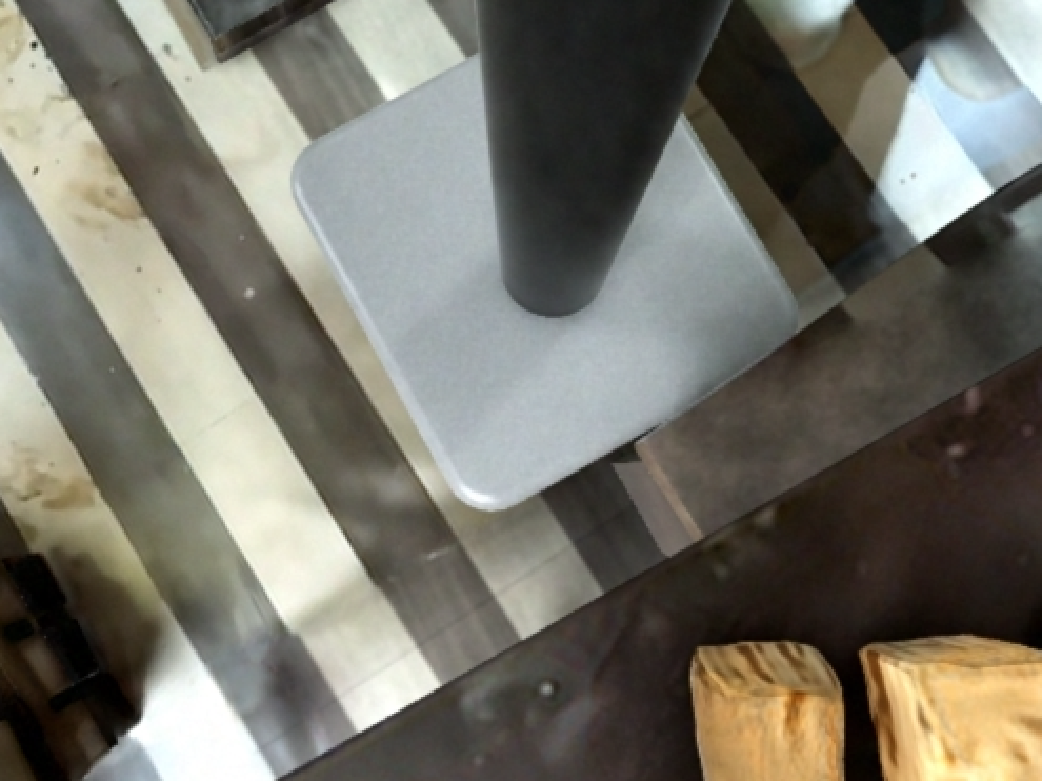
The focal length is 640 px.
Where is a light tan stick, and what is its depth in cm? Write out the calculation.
Pixel: (796, 767)
Edge pixels: (703, 769), (841, 759)
Apparent size = √((841 − 703)² + (769 − 759)²) = 138 px
Physical size ≈ 3.2 cm
Distance = focal length × physical size / apparent size = 640 × 3.2 / 138 = 14.8 cm
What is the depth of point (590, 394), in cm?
75.7
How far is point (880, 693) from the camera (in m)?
0.171
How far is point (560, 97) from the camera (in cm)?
32.0
